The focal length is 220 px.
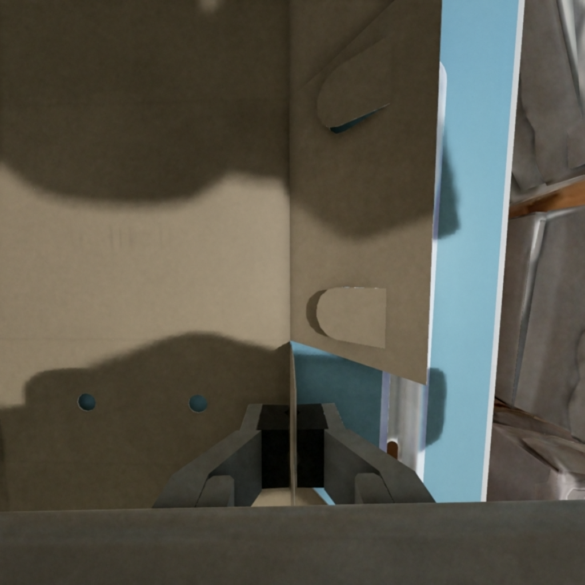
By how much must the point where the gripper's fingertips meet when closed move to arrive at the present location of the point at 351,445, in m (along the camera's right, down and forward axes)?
(0.016, -0.009, -0.027)

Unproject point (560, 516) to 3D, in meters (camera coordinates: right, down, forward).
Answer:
(0.038, 0.032, 0.032)

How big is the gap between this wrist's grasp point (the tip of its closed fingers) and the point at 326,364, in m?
0.036

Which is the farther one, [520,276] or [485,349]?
[520,276]

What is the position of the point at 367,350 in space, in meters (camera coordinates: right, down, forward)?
(0.027, 0.021, 0.080)

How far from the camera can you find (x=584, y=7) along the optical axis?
0.517 ft

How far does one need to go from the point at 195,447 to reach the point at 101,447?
51 mm

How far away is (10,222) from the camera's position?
112 mm

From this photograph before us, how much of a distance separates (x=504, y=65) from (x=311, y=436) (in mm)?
175

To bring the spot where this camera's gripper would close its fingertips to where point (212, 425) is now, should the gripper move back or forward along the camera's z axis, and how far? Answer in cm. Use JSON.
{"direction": "forward", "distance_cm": 3.2}

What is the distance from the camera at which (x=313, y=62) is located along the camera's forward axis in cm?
9.5

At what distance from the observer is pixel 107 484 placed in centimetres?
12.0

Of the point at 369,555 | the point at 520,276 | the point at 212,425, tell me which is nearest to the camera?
the point at 369,555

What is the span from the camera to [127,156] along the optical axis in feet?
0.354

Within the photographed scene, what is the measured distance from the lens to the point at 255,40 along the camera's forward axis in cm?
10.3

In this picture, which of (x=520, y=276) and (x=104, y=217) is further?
(x=520, y=276)

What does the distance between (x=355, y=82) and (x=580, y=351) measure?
0.877 feet

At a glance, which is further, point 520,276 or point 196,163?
point 520,276

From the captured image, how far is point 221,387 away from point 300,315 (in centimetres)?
5.6

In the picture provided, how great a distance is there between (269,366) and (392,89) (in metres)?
0.117

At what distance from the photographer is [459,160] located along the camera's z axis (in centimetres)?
10.5

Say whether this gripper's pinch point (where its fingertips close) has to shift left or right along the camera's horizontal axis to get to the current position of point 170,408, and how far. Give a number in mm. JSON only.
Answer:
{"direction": "left", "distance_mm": 63}

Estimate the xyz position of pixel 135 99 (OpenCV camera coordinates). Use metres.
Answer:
(-0.075, -0.092, 0.106)

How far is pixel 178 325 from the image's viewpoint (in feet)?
0.371

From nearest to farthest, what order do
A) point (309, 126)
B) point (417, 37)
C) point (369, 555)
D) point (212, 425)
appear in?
point (369, 555), point (417, 37), point (309, 126), point (212, 425)

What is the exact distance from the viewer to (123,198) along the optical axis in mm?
110

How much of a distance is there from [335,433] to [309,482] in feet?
0.059
